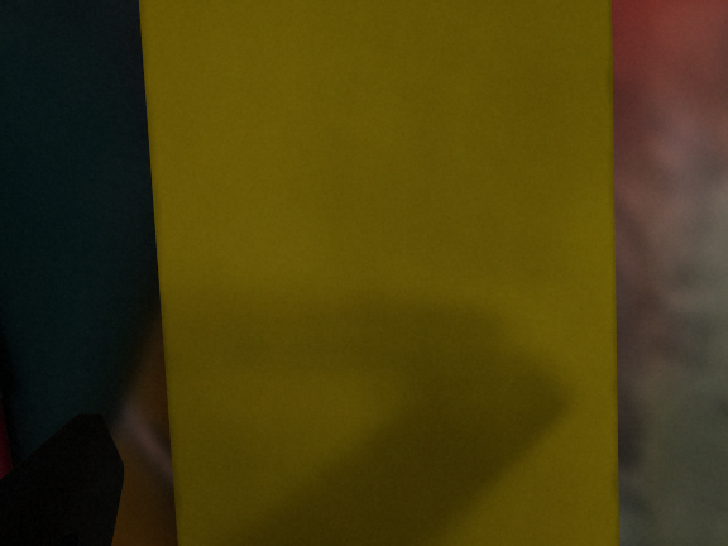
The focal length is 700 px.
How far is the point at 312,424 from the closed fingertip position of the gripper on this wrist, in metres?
0.026

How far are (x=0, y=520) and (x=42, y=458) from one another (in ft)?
0.037

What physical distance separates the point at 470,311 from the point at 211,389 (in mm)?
45

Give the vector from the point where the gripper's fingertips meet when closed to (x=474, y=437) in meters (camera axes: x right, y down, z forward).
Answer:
(0.010, 0.005, 0.018)

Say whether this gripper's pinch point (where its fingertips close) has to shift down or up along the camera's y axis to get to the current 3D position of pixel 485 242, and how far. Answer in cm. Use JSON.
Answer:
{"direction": "up", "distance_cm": 2.8}

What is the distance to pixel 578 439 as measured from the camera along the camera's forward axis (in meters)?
0.115

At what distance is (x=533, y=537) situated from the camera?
0.383 feet

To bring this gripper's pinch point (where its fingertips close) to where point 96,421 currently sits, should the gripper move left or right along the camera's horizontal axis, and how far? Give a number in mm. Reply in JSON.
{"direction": "left", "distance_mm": 45}

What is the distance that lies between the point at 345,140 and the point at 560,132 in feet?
0.114

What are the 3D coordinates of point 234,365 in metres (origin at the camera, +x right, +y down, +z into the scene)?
(-0.021, 0.015, 0.117)

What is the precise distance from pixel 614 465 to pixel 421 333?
40 millimetres

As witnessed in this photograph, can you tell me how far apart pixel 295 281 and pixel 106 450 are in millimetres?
37

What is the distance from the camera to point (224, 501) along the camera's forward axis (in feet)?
0.390

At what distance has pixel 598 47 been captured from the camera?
0.359 ft

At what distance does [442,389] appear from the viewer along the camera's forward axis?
11.5 centimetres

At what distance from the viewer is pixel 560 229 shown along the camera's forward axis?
0.112 meters

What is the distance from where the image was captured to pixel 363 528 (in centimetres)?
11.8

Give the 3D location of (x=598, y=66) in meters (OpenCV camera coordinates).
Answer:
(0.038, -0.033, 0.110)

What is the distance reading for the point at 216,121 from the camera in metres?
0.113

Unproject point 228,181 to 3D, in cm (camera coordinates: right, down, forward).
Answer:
(-2.2, -1.5, 11.4)

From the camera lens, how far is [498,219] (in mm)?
112
